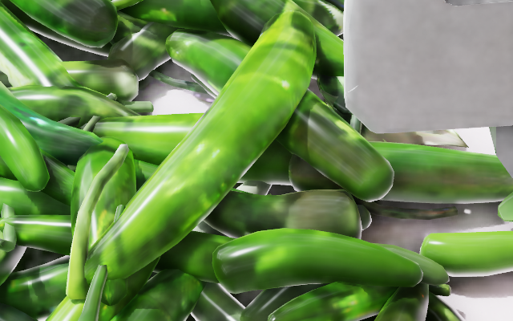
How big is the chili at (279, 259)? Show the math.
Real span ≈ 6.6 cm
Opposite edges: (212, 262), (401, 255)
Apparent span = √((401 − 212)² + (262 − 255)²) = 189 px
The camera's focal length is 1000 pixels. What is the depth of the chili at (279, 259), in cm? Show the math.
Depth = focal length × real span / apparent span = 1000 × 6.6 / 189 = 34.9 cm
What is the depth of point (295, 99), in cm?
38.5
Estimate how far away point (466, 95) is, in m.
0.283
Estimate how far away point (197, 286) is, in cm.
37.0
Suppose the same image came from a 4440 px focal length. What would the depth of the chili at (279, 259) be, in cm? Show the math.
Depth = focal length × real span / apparent span = 4440 × 6.6 / 189 = 155.0 cm
